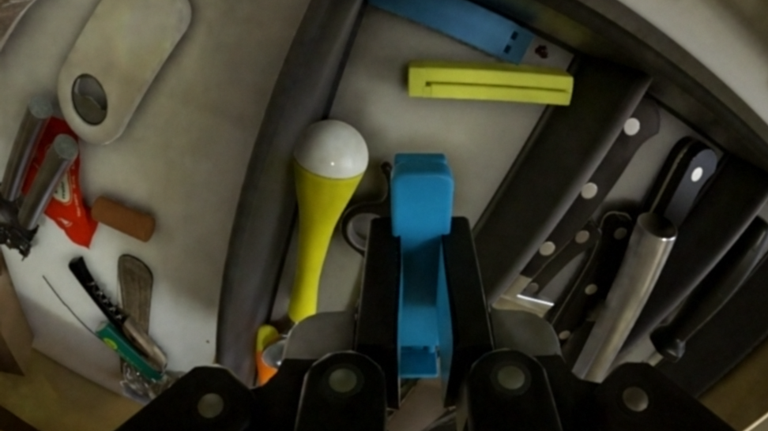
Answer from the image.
- Does the white bottle opener at (x=152, y=23) appear on the left or right relative to the tool tip? Tell me briefly.
- My answer: left.
- Of the metal can opener at (x=58, y=150) and the metal utensil handle at (x=647, y=263), which is nearer to your fingertips? Answer in a sentence.
- Closest is the metal utensil handle.
- fingertips to the knife at (x=682, y=167), forward component along the gripper's axis only? (Unit: mm) Tell me briefly.
- 67 mm or so.
- How much does the wrist need to advance for the fingertips to be even with the white bottle opener at (x=152, y=23)? (Unit: mm) Tell me briefly.
- Around 88 mm forward.
